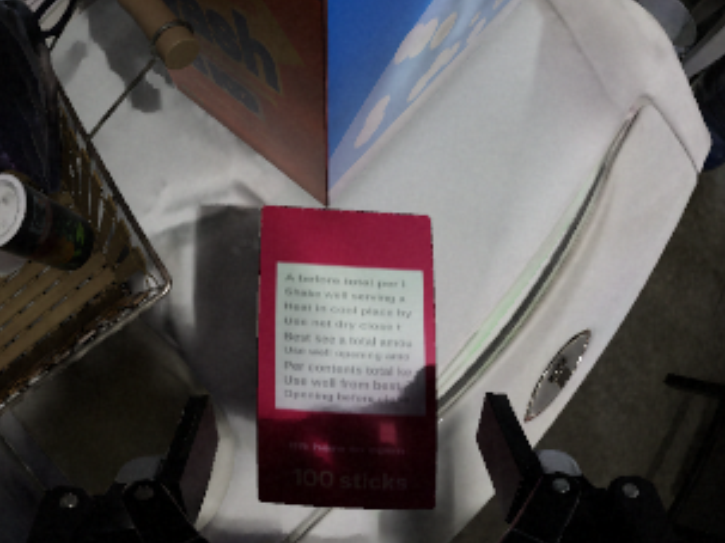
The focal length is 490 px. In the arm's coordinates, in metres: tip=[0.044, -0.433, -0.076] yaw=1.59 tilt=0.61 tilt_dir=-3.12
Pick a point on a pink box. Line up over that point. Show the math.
Pink box: at (384, 407)
Spot straight below the gripper: (346, 392)
Gap right in the image: about 0.014 m
Gap up in the image: about -0.006 m
Image right, in the arm's axes = (cos(yaw), sin(yaw)) = (cos(1.59), sin(1.59)) = (-0.019, 1.000)
Image up, in the arm's axes = (-sin(yaw), cos(yaw)) = (-1.000, -0.019)
Move = gap right * image right + gap up * image up = 0.014 * (-0.019, 1.000) + (-0.006) * (-1.000, -0.019) = (0.006, 0.014) m
Goal = tip + move = (0.044, -0.433) + (0.006, 0.014) = (0.050, -0.419) m
Length of the move = sqrt(0.006^2 + 0.014^2) = 0.015 m
Already lined up (within 0.02 m)? 0.015 < 0.02, so yes
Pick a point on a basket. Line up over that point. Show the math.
Basket: at (173, 49)
Spot straight below the gripper: (346, 392)
Gap right in the image: about -0.073 m
Gap up in the image: about 0.137 m
Image right, in the arm's axes = (cos(yaw), sin(yaw)) = (cos(1.59), sin(1.59)) = (-0.019, 1.000)
Image up, in the arm's axes = (-sin(yaw), cos(yaw)) = (-1.000, -0.019)
Move = gap right * image right + gap up * image up = -0.073 * (-0.019, 1.000) + 0.137 * (-1.000, -0.019) = (-0.136, -0.076) m
Goal = tip + move = (0.044, -0.433) + (-0.136, -0.076) = (-0.092, -0.509) m
Length of the move = sqrt((-0.136)^2 + (-0.076)^2) = 0.156 m
Already lined up (within 0.02 m)? 0.156 >= 0.02, so no
